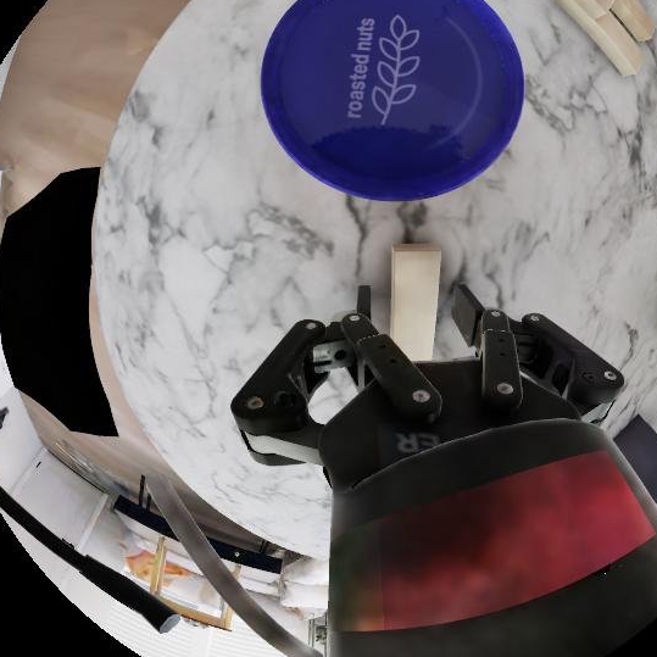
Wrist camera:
how far do the fingers have to go forward to get to pixel (511, 11)
Measure in mm. Leave out the unit.

5

As seen by the hand camera, should the hand move up or down to line up on pixel (511, 11)?

up

To get my fingers lined up with pixel (511, 11), which way and how far do I move sideways in mm? Leave out the unit. Positive means right.

60

